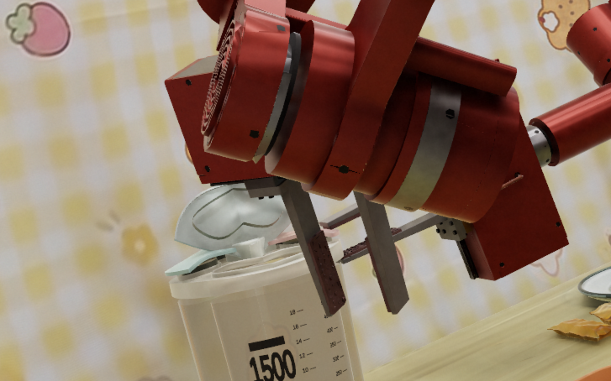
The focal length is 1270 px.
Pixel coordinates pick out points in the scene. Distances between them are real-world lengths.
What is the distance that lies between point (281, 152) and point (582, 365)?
1.829 ft

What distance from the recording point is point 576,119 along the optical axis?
40.64 inches

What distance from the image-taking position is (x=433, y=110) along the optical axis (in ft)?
1.67

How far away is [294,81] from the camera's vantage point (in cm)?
50.4

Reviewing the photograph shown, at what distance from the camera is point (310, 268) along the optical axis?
32.65 inches

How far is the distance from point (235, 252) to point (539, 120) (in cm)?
27.5

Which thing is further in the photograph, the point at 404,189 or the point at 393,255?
the point at 393,255

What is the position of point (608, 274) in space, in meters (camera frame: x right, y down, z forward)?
(0.304, 0.085, 1.269)

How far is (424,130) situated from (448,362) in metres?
0.63

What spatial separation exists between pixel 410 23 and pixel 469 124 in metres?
0.06

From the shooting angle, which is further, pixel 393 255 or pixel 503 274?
pixel 503 274

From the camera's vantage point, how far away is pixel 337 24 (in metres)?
0.56

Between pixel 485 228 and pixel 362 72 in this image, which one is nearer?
pixel 362 72

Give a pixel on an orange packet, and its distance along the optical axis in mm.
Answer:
[596, 331], 1059 mm

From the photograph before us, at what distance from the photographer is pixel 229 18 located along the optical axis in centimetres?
56.4

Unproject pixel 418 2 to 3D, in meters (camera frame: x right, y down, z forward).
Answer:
(0.042, -0.070, 0.470)

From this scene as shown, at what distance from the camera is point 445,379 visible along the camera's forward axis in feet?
3.44

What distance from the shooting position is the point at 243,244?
3.153ft
